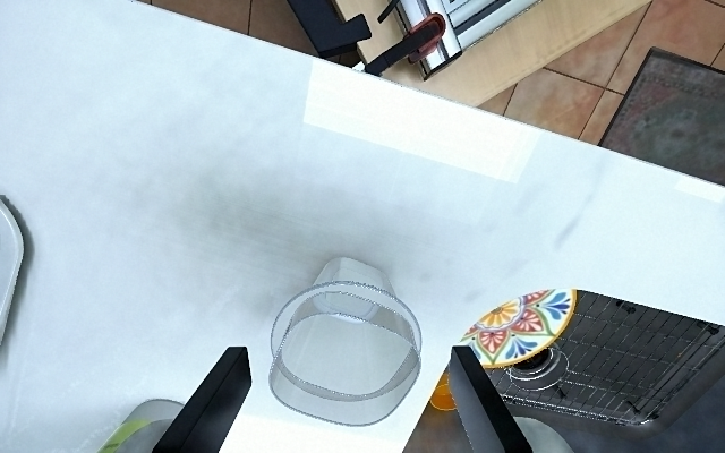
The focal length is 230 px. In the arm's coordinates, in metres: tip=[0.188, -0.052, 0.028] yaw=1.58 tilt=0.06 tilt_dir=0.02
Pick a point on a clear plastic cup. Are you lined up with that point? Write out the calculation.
Clear plastic cup: at (342, 341)
Going straight down, the gripper lands at: (354, 282)
Offset right in the image ~ -0.008 m
Offset up in the image ~ -0.034 m
Image right, in the arm's axes = (cos(yaw), sin(yaw)) = (cos(1.58), sin(1.58)) = (-0.009, 1.000)
Image up, in the arm's axes = (-sin(yaw), cos(yaw)) = (-1.000, -0.009)
Move = offset right * image right + offset up * image up = -0.008 * (-0.009, 1.000) + (-0.034) * (-1.000, -0.009) = (0.034, -0.008) m
Goal = tip + move = (0.188, -0.052) + (0.034, -0.008) = (0.222, -0.060) m
Distance to move = sqrt(0.034**2 + (-0.008)**2) = 0.035 m
Lined up (within 0.02 m)? 0.035 >= 0.02, so no
